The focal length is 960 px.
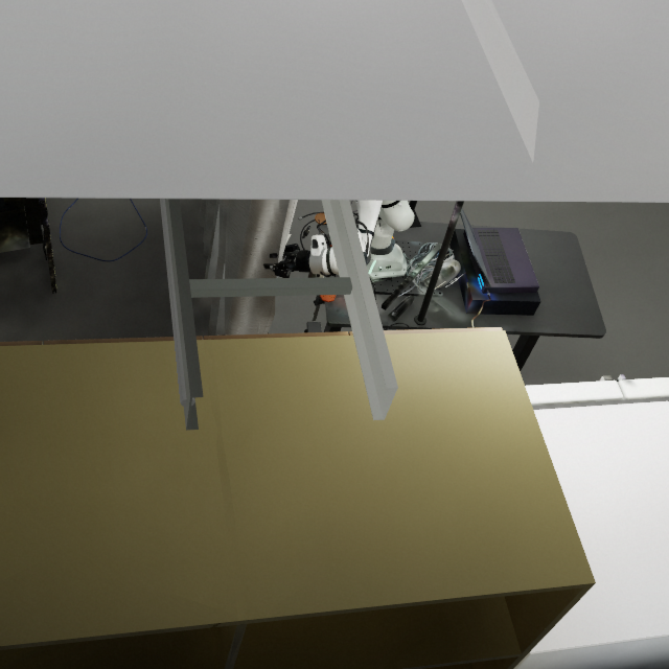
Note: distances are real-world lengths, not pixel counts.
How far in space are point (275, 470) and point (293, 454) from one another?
0.177 feet

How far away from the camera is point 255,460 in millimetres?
1883

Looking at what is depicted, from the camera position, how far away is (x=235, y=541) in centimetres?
176.9

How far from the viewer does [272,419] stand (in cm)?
194.9

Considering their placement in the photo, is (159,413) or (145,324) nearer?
(159,413)

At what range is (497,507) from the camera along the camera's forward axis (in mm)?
1920

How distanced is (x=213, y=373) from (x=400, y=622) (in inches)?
27.54

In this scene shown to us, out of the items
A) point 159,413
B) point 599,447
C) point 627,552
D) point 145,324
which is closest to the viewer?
point 159,413

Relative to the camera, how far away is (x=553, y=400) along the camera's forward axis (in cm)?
271.7

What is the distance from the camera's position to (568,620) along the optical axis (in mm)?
2317

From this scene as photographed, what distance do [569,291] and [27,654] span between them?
9.529 feet

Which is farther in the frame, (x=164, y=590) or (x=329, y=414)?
(x=329, y=414)

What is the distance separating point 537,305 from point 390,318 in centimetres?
63.3

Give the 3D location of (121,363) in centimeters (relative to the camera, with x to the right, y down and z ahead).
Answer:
(-43.5, 5.9, 196.5)

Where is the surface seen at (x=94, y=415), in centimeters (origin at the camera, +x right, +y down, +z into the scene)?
(-46.9, 15.8, 187.8)

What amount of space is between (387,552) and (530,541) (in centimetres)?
29.4

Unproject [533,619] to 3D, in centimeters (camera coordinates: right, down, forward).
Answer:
(43.0, 61.6, 207.8)

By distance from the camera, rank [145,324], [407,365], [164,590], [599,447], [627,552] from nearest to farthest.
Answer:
[164,590]
[407,365]
[627,552]
[599,447]
[145,324]

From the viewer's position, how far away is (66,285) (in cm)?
478.8

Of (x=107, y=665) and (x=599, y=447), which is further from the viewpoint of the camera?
(x=599, y=447)

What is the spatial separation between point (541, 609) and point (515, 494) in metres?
0.285

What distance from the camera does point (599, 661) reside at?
7.878 ft

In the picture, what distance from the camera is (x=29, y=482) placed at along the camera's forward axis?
176.6cm
